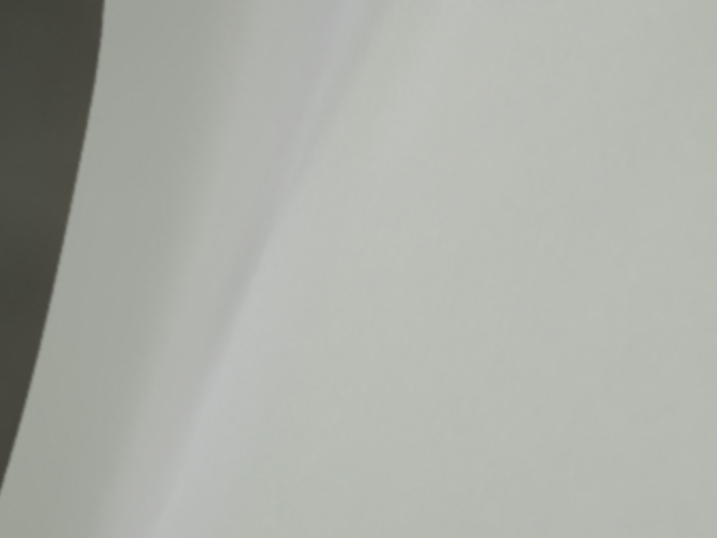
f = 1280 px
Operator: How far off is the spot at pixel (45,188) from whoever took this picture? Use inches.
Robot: roughly 38.1 in
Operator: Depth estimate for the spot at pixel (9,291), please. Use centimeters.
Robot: roughly 94.5 cm
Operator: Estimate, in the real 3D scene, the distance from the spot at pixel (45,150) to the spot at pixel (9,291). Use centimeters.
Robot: roughly 11.0 cm
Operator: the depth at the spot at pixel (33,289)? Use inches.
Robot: roughly 37.5 in
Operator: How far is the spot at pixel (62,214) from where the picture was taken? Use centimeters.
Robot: roughly 96.9 cm
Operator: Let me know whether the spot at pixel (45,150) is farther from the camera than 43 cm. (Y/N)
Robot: Y
